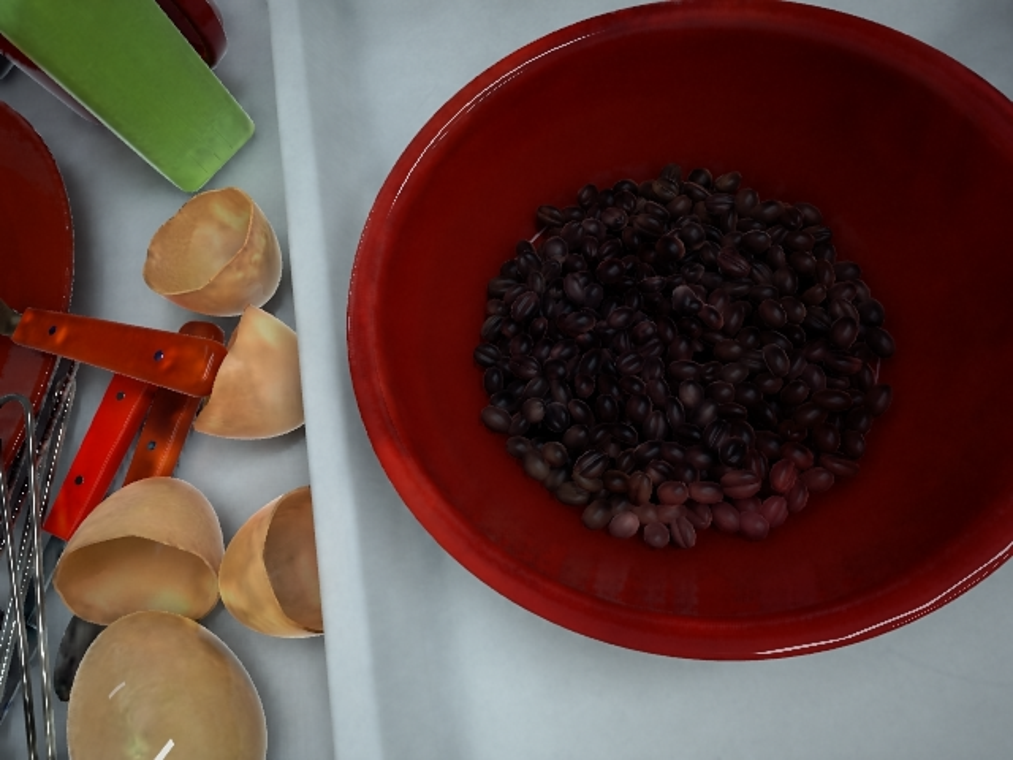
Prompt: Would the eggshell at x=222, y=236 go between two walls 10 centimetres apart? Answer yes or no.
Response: yes

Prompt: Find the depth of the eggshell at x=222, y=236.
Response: Around 24 centimetres.

